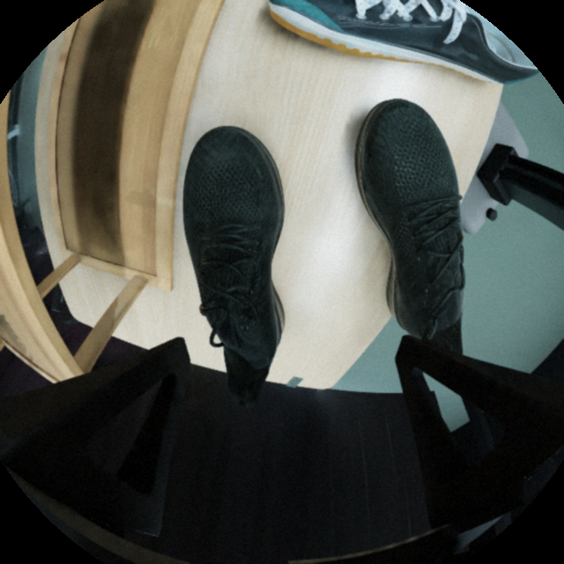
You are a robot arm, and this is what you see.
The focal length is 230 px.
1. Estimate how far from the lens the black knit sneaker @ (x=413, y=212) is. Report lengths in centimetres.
15.5 centimetres.
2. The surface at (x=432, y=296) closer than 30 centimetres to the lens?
Yes.
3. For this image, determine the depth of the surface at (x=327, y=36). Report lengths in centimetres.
10.4 centimetres.
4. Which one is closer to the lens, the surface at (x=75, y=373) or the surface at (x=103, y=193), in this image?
The surface at (x=75, y=373).
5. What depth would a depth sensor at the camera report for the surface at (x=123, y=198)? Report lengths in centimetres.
21.2 centimetres.
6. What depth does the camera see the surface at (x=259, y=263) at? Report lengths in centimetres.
18.4 centimetres.
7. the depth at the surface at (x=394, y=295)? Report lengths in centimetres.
25.1 centimetres.
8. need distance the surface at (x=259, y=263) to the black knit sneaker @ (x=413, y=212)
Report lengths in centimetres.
13.1 centimetres.
